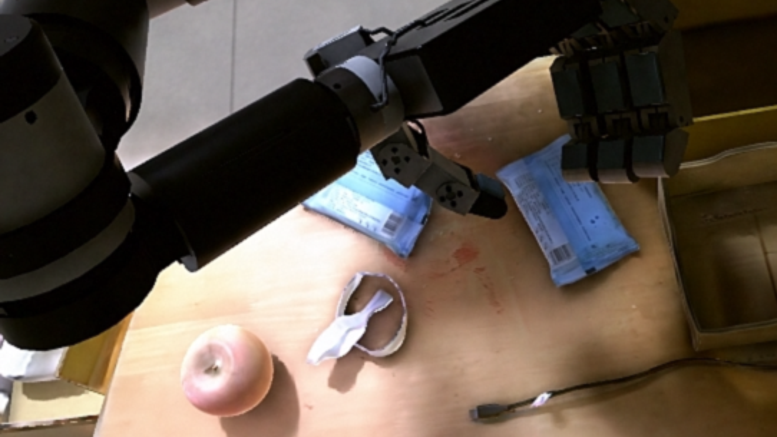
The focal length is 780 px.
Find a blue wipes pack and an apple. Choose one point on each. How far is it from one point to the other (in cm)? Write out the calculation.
Blue wipes pack: at (556, 211), depth ≈ 66.8 cm
Apple: at (238, 363), depth ≈ 63.8 cm
Gap across the image ≈ 29.2 cm
Depth gap = 66.8 - 63.8 = 3.0 cm
Straight-line distance = √(gap across the image² + depth gap²) = √(29.2² + 3.0²) = 29.4 cm
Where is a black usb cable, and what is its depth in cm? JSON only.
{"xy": [475, 413], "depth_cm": 64.5}
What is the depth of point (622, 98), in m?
0.481
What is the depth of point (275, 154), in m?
0.332
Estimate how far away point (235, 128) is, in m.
0.332
